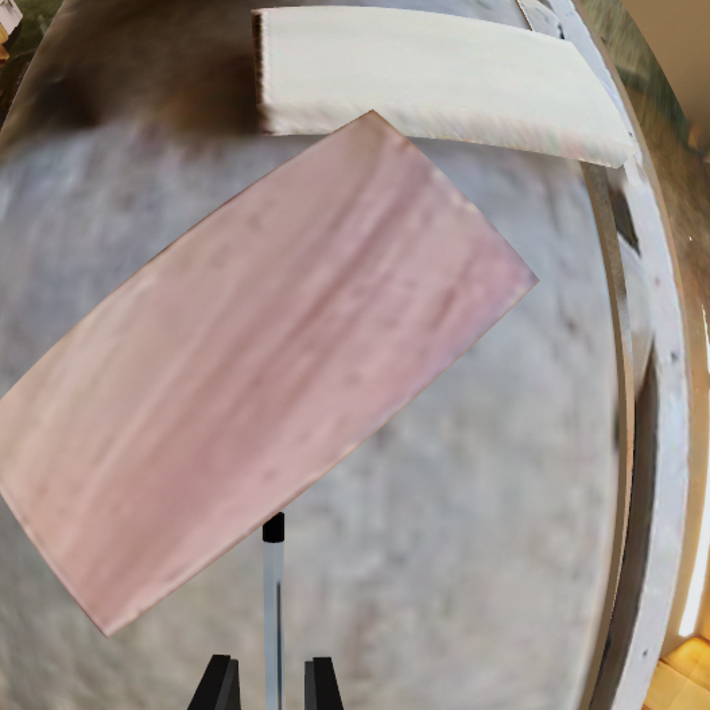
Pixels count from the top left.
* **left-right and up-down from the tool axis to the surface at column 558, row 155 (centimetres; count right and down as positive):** +14.1, -23.1
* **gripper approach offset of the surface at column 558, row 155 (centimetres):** 1.2
